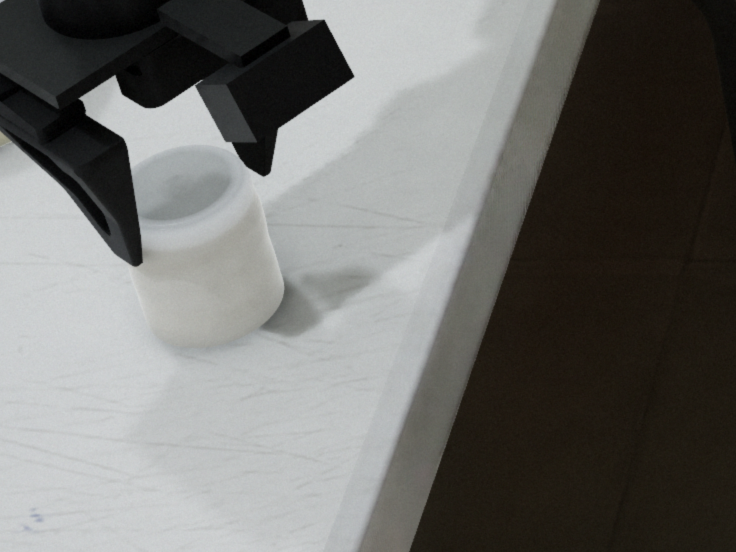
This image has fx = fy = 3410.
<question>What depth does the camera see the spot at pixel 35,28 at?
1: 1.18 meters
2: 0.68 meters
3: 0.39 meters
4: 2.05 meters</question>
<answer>1: 1.18 meters</answer>
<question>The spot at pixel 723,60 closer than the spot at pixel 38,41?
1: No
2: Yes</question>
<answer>1: No</answer>
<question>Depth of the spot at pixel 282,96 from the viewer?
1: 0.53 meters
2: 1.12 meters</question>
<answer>2: 1.12 meters</answer>
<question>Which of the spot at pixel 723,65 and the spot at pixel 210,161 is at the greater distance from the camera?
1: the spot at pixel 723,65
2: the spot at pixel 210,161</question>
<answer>1: the spot at pixel 723,65</answer>
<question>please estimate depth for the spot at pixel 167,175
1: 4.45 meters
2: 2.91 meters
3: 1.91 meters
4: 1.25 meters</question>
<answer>4: 1.25 meters</answer>
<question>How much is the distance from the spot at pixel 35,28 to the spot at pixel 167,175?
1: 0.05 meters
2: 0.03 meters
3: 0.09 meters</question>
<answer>3: 0.09 meters</answer>
